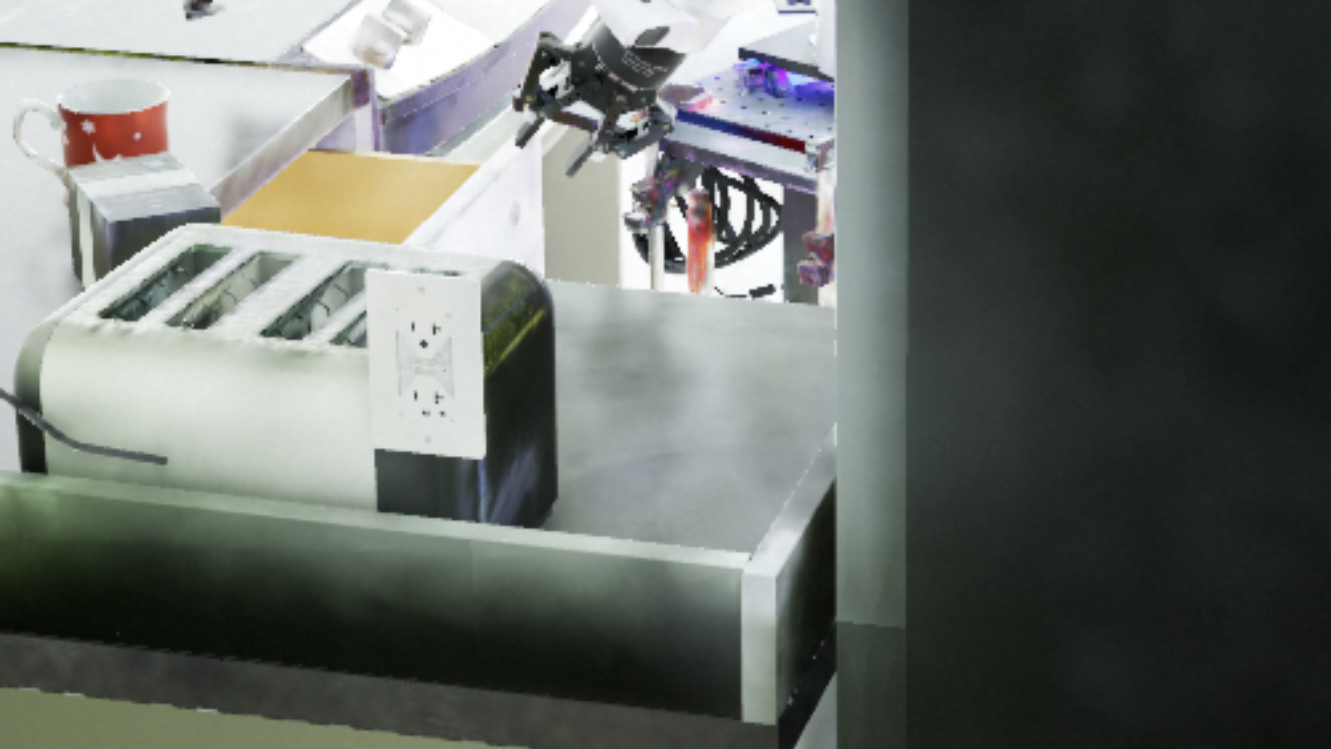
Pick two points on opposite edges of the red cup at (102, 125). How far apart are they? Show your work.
Physical span ≈ 13.0 cm
Endpoints: (21, 148), (167, 108)
Span in the image = √((167 − 21)² + (148 − 108)²) = 151 px
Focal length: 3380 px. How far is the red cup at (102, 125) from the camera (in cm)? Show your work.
Distance from the camera = focal length × physical span / span in the image = 3380 × 13.0 / 151 = 291.0 cm
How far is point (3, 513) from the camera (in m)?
2.10
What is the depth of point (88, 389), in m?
2.10
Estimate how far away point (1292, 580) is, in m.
1.98
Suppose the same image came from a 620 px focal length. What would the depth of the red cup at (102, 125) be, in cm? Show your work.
Distance from the camera = focal length × physical span / span in the image = 620 × 13.0 / 151 = 53.4 cm
